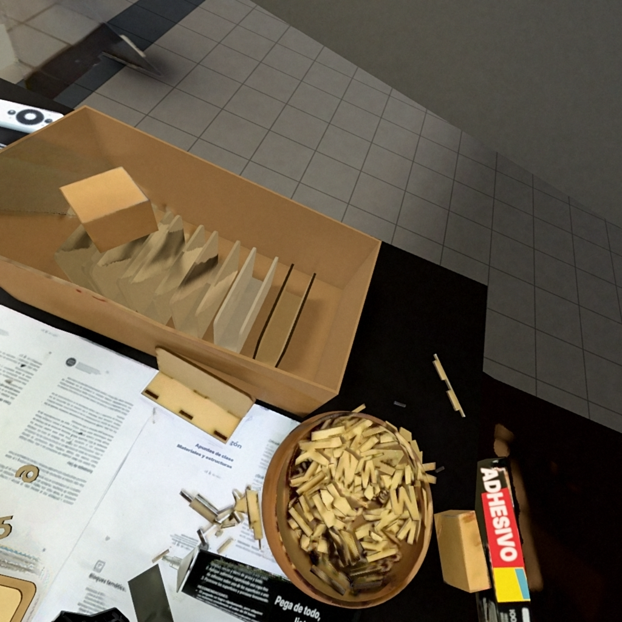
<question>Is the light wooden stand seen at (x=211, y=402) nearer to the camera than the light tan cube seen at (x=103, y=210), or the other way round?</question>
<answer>The light tan cube.</answer>
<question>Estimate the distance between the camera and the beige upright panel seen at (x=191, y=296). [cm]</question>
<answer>It's roughly 37.1 cm from the lens.</answer>
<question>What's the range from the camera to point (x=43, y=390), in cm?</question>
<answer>Maybe 32.4 cm.</answer>
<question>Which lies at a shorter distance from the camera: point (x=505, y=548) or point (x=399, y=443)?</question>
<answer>It's point (x=399, y=443).</answer>
